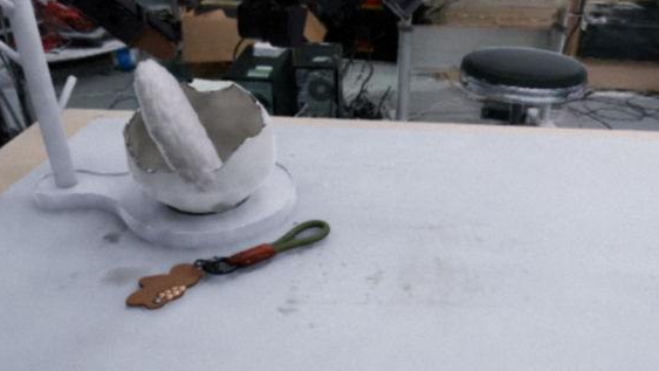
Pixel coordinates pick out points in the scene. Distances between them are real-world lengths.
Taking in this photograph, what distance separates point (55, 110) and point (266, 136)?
20.3cm

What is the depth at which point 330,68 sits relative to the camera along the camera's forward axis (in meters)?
2.037

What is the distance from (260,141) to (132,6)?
6.17 inches

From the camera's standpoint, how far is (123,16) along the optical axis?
42.7 centimetres

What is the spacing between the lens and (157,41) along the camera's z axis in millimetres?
448

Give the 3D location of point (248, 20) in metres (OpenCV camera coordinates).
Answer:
(-0.060, -0.128, 0.483)

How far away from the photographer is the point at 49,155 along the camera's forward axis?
2.018 feet

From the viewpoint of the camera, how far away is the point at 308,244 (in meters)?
0.546

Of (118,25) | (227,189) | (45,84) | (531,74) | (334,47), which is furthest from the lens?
(334,47)

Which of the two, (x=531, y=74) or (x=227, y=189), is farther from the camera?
(x=531, y=74)

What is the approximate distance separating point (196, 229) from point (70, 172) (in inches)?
6.30

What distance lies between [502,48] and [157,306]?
132.9cm

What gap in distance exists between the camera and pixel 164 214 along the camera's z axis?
1.911ft

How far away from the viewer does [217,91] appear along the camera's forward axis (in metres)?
0.586

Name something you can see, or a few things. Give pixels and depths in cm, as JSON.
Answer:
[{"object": "keychain", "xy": [163, 283], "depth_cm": 50.1}, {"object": "white furry round pouch", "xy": [162, 125], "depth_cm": 50.1}, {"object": "white stand", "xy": [210, 229], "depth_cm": 55.7}]

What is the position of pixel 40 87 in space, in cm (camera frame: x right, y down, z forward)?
(-25.8, -8.7, 58.4)

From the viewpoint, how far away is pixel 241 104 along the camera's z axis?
2.025ft
